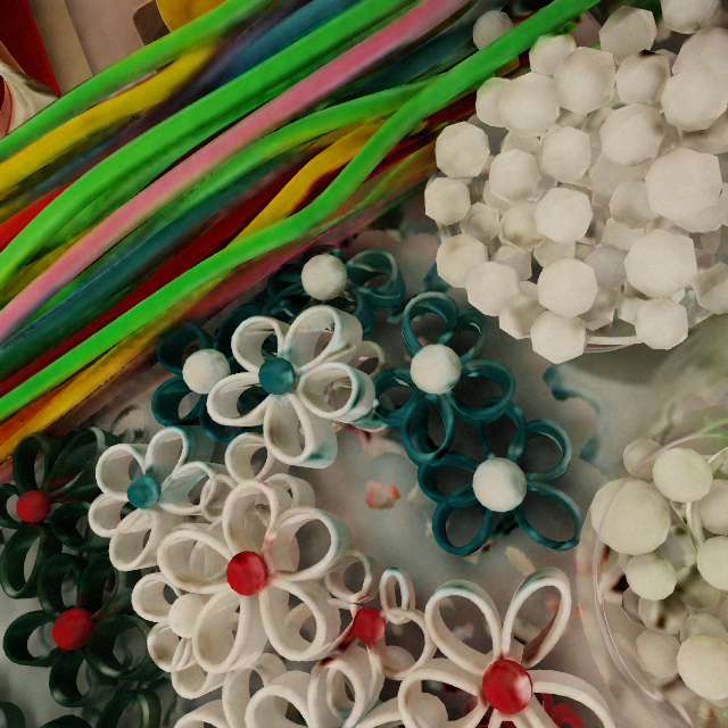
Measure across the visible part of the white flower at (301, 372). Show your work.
Actual span: about 4.2 cm
Endpoints: (266, 443), (334, 307)
Apparent span = sqrt((334 - 266)^2 + (443 - 307)^2) = 152 px
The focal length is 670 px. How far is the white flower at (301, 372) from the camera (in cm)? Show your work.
Distance from the camera = focal length * actual span / apparent span = 670 * 4.2 / 152 = 18.5 cm
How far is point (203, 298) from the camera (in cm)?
21.4
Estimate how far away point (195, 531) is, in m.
0.18
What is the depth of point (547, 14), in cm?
16.3
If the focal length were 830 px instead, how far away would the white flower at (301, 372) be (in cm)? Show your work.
Distance from the camera = focal length * actual span / apparent span = 830 * 4.2 / 152 = 22.9 cm
